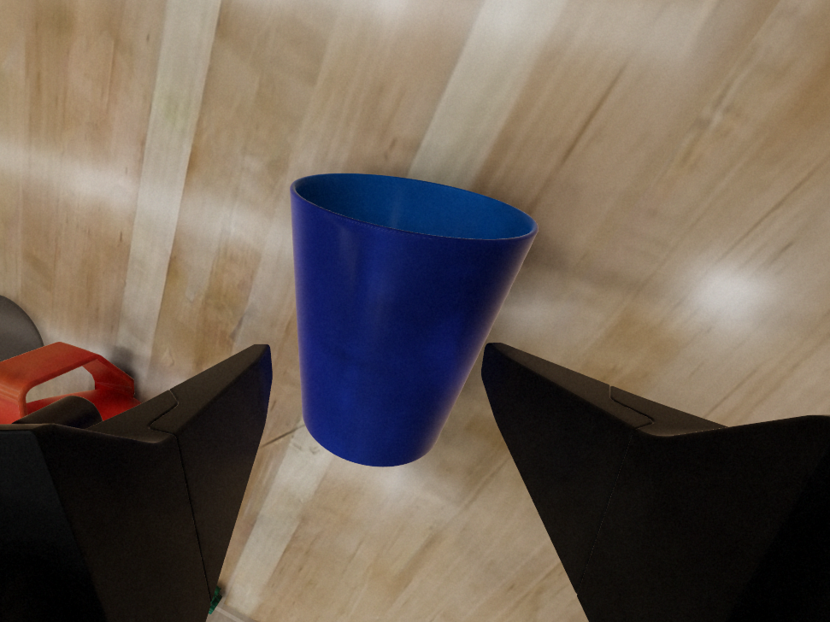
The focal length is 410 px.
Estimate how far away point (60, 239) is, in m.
0.254
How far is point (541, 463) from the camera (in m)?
0.085
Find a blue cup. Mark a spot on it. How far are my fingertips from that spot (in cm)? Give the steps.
Where the fingertips would meet: at (377, 362), depth ≈ 11.3 cm
Blue cup: at (432, 307), depth ≈ 11.7 cm
Forward = object depth − fingertip depth = 11.7 − 11.3 = 0.4 cm
Right of the fingertips ≈ 1.6 cm
Down from the fingertips ≈ -1.5 cm
Distance = √(forward² + right² + down²) = √(0.4² + 1.6² + (-1.5)²) = 2.2 cm
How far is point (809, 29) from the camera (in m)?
0.126
